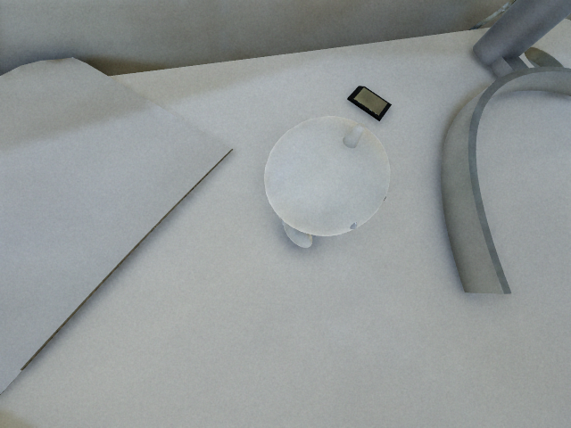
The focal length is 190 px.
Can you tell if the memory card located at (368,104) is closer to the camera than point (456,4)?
yes
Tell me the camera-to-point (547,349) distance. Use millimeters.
113 millimetres
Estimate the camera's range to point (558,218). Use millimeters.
153 millimetres
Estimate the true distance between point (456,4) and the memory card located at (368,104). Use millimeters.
229 millimetres
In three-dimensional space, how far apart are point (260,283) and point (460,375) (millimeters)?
114 millimetres
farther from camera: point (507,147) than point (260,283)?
yes
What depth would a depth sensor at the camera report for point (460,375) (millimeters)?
100 millimetres
